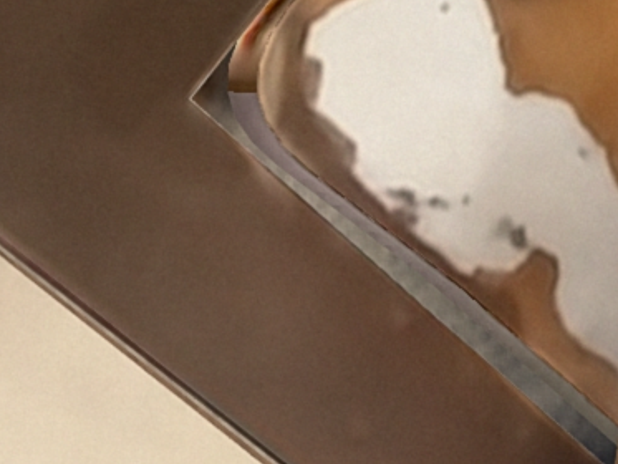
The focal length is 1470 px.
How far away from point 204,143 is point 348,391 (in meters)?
0.062

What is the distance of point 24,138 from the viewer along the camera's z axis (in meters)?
0.280

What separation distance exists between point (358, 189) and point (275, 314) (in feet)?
0.101

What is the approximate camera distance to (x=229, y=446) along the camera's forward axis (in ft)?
3.828

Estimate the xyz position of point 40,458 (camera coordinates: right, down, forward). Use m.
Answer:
(-0.203, 0.171, 1.111)

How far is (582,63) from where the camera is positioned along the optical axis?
320 millimetres

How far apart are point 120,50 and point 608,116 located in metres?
0.109

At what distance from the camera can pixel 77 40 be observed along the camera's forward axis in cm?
28.2

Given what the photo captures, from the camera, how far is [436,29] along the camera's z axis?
1.001 ft

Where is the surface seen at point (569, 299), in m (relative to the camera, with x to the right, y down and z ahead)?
(0.057, 0.015, 0.321)

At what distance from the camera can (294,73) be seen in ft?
0.964

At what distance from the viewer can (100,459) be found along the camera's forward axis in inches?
44.43

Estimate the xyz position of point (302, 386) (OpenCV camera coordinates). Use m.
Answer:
(-0.001, 0.032, 0.307)

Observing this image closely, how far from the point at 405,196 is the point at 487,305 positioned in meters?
0.031

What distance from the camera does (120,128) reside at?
287mm

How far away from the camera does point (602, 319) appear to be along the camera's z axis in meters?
0.325
